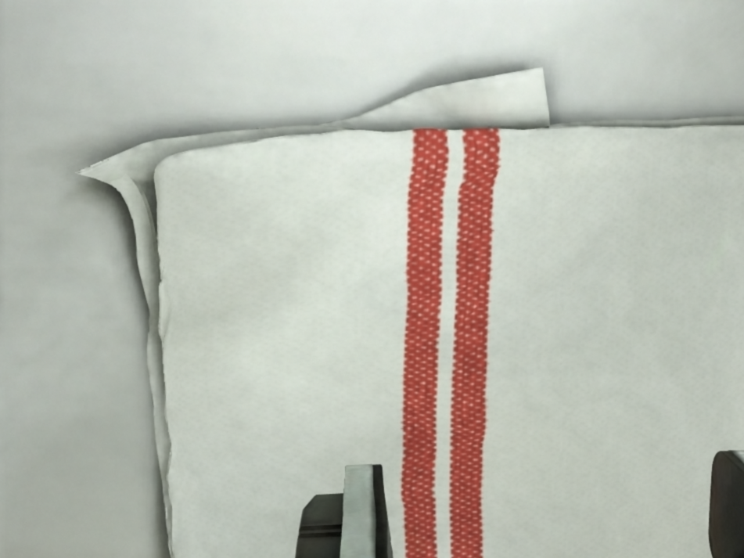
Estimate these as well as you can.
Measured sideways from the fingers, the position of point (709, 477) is 2.8 inches to the right.
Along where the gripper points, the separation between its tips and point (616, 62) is 4.6 inches.
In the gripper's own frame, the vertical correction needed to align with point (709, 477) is 1.8 inches down.
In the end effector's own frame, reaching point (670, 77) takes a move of 2.2 inches to the right, 2.9 inches up and 4.6 inches forward.
